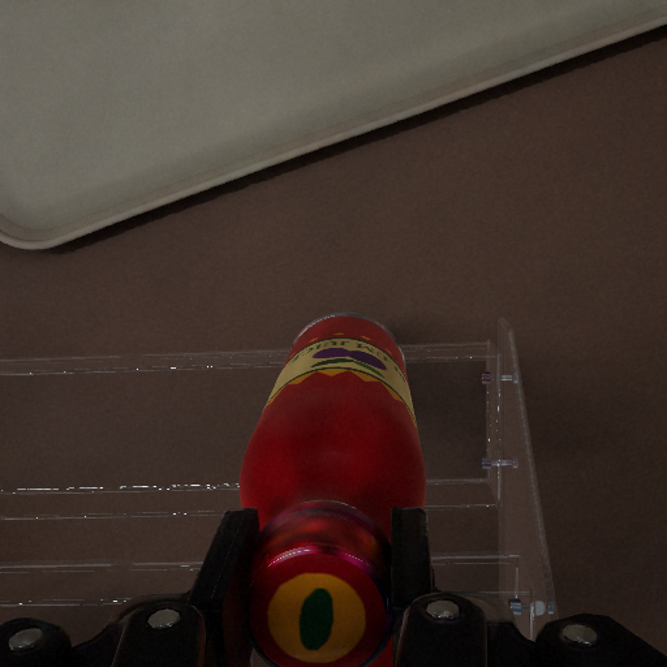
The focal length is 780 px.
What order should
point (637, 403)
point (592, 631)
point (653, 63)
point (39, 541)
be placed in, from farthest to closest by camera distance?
1. point (39, 541)
2. point (637, 403)
3. point (653, 63)
4. point (592, 631)

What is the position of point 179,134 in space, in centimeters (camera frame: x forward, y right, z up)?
(36.2, -7.2, 9.2)

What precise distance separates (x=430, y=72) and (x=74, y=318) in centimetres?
20.7

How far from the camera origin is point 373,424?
0.610 ft

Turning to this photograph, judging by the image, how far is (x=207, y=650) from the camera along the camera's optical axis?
0.384 feet

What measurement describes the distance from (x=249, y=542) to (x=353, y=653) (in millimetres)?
27

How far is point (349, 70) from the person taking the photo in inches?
13.89

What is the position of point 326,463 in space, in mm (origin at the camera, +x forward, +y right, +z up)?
(172, -2, -29)

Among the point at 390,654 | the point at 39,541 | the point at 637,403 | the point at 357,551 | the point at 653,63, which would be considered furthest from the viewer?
the point at 39,541

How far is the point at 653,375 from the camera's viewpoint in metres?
0.378

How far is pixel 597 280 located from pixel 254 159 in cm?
17.1

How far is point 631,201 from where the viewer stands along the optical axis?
1.189 feet

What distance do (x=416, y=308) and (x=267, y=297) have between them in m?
0.072

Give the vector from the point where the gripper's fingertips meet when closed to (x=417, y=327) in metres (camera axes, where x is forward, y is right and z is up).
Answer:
(0.218, 0.043, 0.048)

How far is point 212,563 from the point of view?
0.134 metres

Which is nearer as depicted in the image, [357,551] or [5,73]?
[357,551]

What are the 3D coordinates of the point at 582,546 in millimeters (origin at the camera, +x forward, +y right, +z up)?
(397, 127, -108)

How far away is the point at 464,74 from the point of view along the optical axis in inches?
13.77

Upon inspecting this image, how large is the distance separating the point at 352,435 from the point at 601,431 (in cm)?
24.3

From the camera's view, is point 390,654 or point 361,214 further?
point 361,214

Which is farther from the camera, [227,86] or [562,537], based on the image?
[562,537]

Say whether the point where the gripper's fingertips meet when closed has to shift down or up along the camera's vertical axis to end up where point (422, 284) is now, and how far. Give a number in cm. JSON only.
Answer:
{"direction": "up", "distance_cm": 6.8}

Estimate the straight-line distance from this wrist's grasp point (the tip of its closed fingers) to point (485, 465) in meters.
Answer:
0.220

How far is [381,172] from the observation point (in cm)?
36.5

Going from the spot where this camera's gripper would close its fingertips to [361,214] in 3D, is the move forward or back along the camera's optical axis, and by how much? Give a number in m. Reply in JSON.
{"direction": "forward", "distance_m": 0.209}

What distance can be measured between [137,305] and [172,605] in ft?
0.917

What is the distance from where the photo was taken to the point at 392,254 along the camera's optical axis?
0.372 metres
